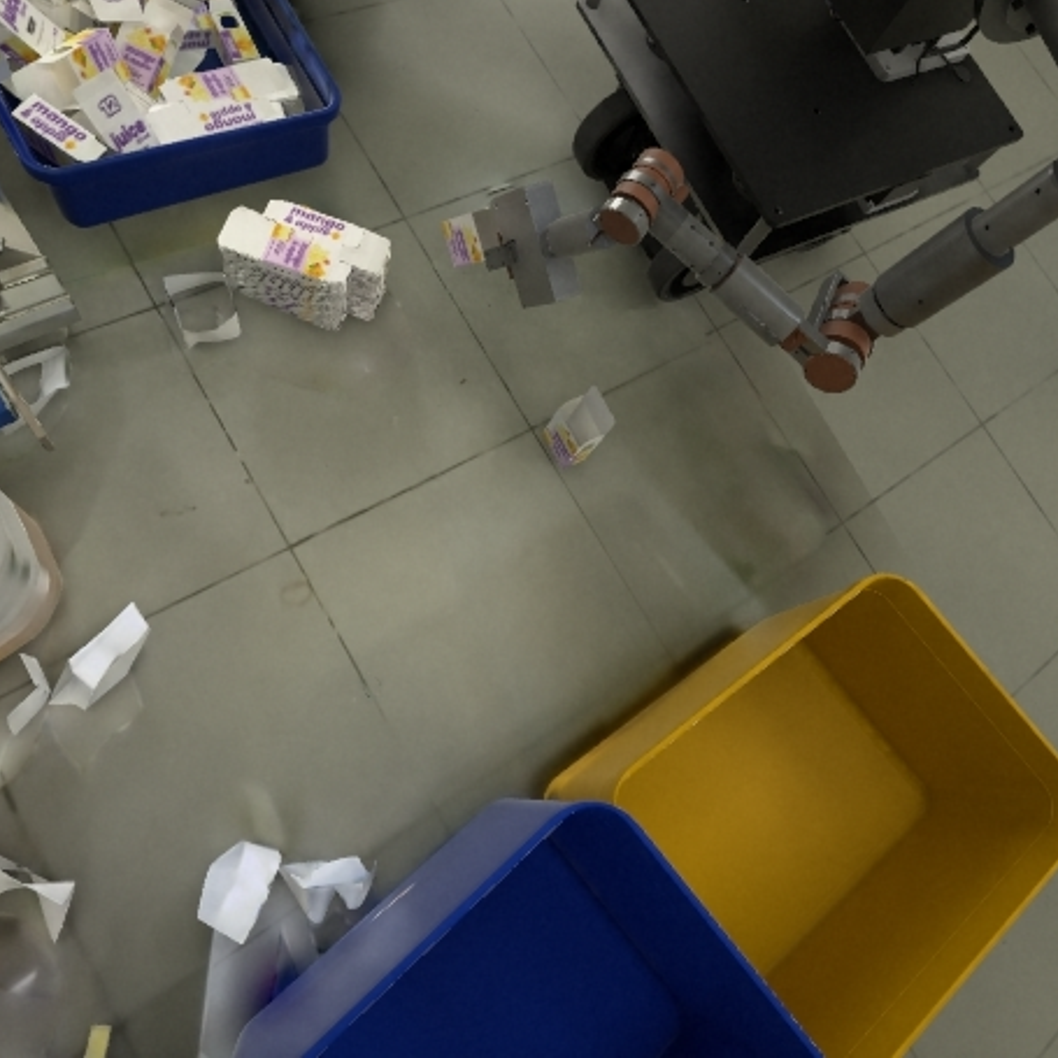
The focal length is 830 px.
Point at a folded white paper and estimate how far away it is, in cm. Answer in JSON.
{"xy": [89, 682], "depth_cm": 96.0}
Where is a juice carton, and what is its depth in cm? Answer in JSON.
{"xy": [29, 43], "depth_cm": 109.5}
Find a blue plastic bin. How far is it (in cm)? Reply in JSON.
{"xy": [154, 187], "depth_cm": 115.9}
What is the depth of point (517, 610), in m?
1.190
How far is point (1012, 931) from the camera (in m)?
1.264
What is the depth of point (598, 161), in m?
1.435
